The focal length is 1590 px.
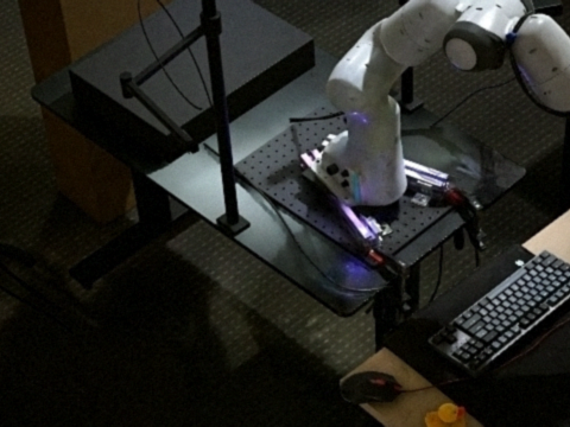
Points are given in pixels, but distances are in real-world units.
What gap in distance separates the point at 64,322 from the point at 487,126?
1417 millimetres

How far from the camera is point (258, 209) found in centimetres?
353.6

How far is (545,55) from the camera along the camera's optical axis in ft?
9.515

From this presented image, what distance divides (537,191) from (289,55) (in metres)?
1.120

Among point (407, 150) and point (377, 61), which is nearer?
point (377, 61)

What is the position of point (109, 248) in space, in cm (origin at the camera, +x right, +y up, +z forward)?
(-48.5, -9.7, 439.1)

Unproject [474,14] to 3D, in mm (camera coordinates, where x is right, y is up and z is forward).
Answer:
(353, 370, 2951)

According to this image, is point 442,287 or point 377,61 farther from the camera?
point 442,287

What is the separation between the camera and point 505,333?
314.7 cm

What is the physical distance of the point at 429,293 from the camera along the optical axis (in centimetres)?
432.1

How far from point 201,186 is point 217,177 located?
0.047 metres

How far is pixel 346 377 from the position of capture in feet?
10.307

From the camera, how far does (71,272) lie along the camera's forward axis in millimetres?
4336

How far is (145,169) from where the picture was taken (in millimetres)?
3651

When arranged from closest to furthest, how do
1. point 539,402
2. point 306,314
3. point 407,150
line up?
point 539,402, point 407,150, point 306,314

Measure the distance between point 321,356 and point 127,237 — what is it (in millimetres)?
660

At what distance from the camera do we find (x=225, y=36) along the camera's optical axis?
3842 mm
